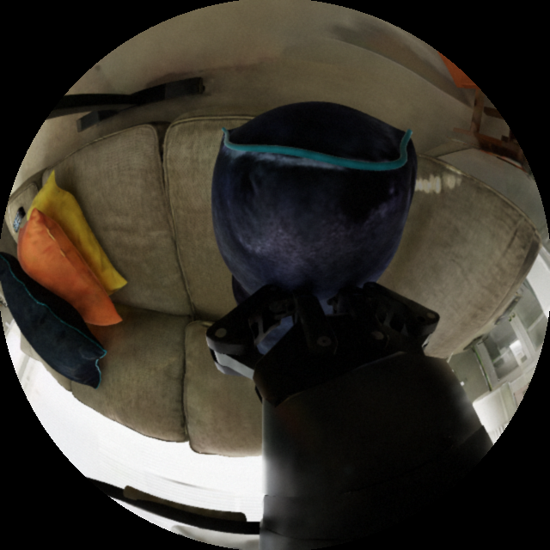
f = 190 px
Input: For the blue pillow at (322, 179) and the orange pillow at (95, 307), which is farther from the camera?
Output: The orange pillow.
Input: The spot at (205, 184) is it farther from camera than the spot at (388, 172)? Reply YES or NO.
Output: YES.
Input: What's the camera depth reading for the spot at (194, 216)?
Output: Roughly 367 mm.
